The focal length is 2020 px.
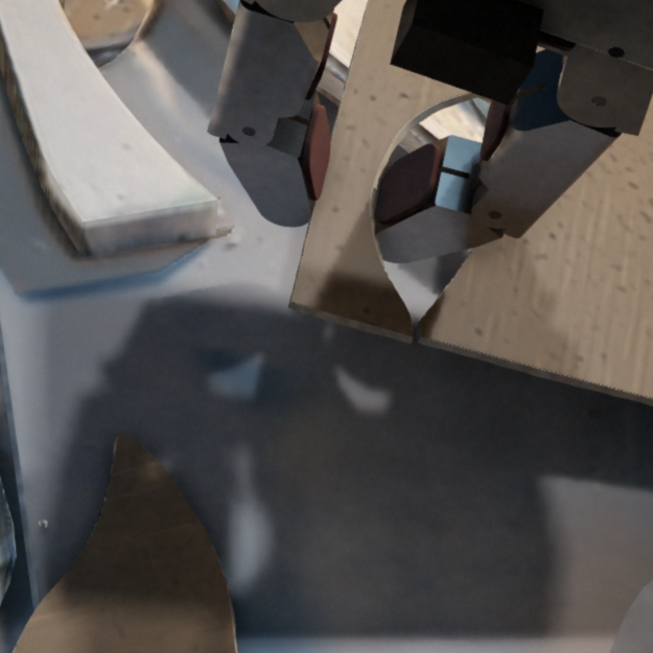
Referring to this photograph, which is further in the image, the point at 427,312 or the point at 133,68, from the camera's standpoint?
the point at 133,68

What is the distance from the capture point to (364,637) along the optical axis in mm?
718

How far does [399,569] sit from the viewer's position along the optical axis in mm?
739

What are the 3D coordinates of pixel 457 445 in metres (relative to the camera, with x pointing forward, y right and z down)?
(0.780, 0.050, 0.046)

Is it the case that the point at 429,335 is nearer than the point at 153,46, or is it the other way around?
the point at 429,335

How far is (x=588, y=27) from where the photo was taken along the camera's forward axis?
636 millimetres

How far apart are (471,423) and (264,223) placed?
13.3 cm

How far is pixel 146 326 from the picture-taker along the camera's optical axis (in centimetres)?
80.9

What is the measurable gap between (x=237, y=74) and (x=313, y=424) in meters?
0.154

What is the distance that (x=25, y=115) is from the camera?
2.828 ft

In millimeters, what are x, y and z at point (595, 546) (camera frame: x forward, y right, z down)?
(753, 100, 82)

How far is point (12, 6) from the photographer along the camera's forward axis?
2.980ft

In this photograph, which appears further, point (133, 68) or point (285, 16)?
point (133, 68)

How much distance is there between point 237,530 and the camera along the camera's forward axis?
2.446 ft

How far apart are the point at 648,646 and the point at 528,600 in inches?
25.50

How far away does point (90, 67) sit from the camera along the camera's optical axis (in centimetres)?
88.5

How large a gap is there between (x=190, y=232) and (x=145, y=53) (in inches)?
4.68

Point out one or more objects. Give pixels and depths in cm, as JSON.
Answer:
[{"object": "white foam offcut", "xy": [147, 193], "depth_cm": 83.5}]
